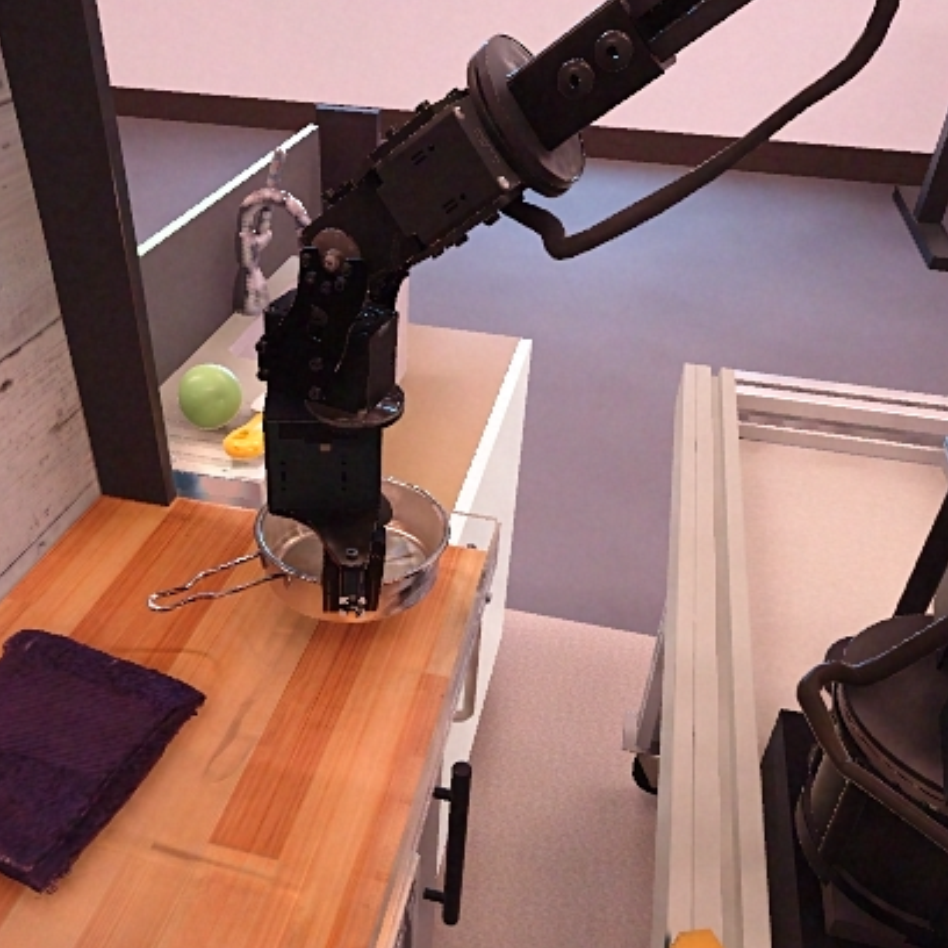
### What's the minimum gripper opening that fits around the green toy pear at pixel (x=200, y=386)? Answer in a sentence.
The green toy pear at pixel (x=200, y=386) measures 3.8 centimeters across.

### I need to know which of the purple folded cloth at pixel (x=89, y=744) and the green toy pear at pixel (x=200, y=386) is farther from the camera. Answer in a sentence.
Between the purple folded cloth at pixel (x=89, y=744) and the green toy pear at pixel (x=200, y=386), the more distant from the lens is the green toy pear.

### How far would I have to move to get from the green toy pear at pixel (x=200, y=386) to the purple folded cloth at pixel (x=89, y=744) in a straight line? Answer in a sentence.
The estimated distance from the purple folded cloth at pixel (x=89, y=744) to the green toy pear at pixel (x=200, y=386) is 24.5 centimeters.

